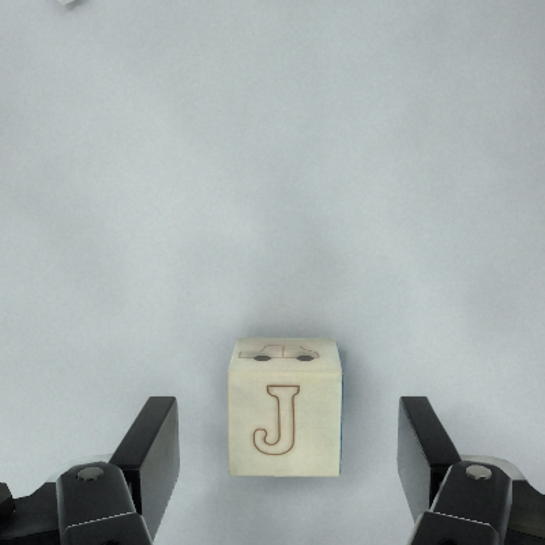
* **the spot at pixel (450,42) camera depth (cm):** 17.8
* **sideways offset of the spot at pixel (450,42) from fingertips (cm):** 4.4 to the right
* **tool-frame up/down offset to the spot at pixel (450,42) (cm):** 9.9 up
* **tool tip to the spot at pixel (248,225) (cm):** 5.8
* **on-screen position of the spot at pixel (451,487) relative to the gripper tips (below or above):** below
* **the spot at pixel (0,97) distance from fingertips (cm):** 12.0
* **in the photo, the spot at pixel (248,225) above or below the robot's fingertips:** above
